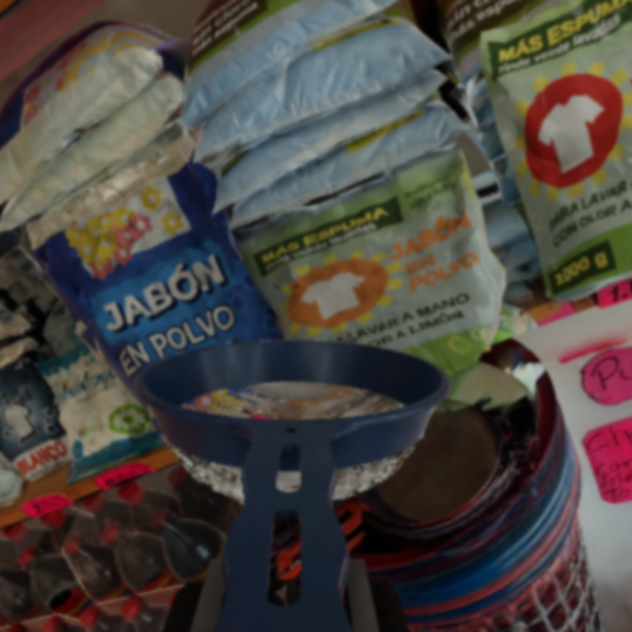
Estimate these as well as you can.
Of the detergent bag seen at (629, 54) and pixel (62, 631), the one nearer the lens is the detergent bag seen at (629, 54).
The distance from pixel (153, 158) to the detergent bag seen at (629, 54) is 0.318 metres.
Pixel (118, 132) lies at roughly 0.432 metres from the camera.
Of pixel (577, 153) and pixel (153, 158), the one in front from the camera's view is pixel (577, 153).
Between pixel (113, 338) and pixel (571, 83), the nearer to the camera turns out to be pixel (571, 83).
